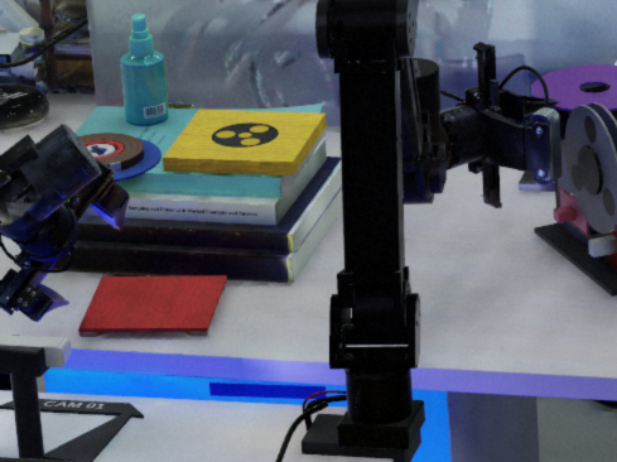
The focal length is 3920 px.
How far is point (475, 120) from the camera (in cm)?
390.0
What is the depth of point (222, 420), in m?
3.72
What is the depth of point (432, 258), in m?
4.05
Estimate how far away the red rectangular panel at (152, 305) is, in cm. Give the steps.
Real size ≈ 13.0 cm
Endpoints: (88, 306), (216, 305)
Apparent size = √((216 − 88)² + (306 − 305)²) = 128 px
Depth = focal length × real size ÷ apparent size = 3920 × 13.0 ÷ 128 = 398.1 cm
